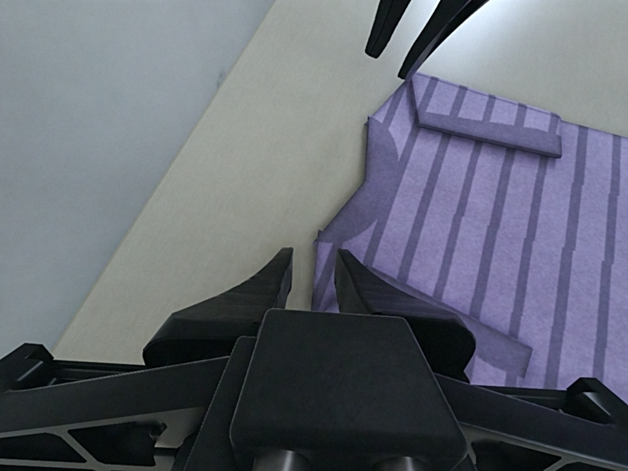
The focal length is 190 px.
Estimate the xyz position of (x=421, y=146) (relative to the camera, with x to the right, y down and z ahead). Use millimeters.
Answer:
(92, -76, 165)

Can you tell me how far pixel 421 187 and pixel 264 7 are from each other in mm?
264

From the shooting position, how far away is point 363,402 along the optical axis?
1.9cm

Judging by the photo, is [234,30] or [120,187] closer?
[120,187]

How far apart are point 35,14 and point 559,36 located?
407 millimetres

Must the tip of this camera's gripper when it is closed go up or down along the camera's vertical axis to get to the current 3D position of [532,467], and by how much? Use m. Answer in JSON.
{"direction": "down", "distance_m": 0.033}

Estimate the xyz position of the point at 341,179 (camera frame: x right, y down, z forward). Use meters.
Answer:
(0.024, -0.048, 0.165)

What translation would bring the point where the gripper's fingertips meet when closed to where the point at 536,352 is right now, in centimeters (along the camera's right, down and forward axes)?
(14.4, 6.1, 0.4)

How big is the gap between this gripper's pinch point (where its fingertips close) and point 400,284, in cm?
6.3

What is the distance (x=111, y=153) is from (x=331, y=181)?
0.519 ft

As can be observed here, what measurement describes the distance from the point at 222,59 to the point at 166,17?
0.193 ft

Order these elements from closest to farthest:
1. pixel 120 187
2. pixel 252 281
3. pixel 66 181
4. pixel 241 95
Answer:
pixel 252 281
pixel 66 181
pixel 120 187
pixel 241 95

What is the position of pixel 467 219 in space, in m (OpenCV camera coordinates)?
(0.119, -0.013, 0.149)

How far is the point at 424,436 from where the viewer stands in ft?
0.057

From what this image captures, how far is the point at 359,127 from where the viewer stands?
17.7 cm

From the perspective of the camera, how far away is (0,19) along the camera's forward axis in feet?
0.267

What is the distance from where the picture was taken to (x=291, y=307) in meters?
0.142

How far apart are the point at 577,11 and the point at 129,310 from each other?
0.515 metres

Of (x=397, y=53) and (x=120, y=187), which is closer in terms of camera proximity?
(x=120, y=187)

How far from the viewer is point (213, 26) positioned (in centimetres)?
16.8

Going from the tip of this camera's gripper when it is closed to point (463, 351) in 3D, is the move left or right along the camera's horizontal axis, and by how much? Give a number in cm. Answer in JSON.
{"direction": "right", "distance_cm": 3.8}

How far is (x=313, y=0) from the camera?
0.722ft

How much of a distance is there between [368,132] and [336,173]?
0.155 ft

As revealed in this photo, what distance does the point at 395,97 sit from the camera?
0.178 metres

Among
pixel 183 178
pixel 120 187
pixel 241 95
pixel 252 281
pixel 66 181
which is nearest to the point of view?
pixel 252 281

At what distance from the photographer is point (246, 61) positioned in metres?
0.201
